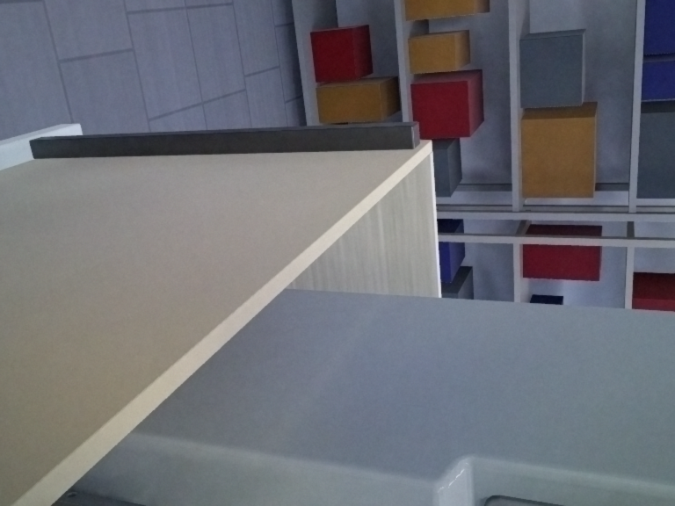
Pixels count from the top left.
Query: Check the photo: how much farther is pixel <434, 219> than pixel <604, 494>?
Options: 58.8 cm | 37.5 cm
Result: 37.5 cm
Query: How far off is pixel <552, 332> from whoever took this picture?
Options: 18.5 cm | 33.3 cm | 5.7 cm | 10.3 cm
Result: 33.3 cm
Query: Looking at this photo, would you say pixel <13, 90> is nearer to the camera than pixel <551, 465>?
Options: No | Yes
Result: No
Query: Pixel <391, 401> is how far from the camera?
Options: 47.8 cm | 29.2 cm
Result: 29.2 cm
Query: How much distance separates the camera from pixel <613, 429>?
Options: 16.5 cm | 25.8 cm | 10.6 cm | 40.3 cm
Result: 25.8 cm
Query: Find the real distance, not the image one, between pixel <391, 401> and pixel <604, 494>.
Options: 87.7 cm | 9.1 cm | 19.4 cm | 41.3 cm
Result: 9.1 cm
